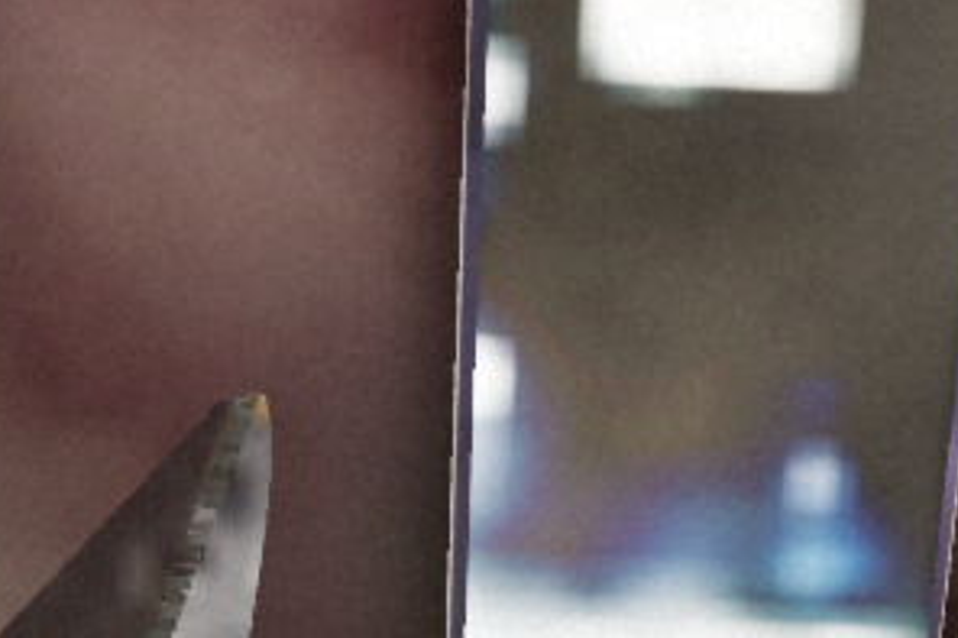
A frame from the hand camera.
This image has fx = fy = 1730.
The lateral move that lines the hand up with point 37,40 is 6 centimetres to the left.
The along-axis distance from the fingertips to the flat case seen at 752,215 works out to 6 centimetres.
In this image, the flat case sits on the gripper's right.
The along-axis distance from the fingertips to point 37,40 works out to 8 centimetres.
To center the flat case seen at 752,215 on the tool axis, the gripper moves 1 centimetre to the right and 2 centimetres down.
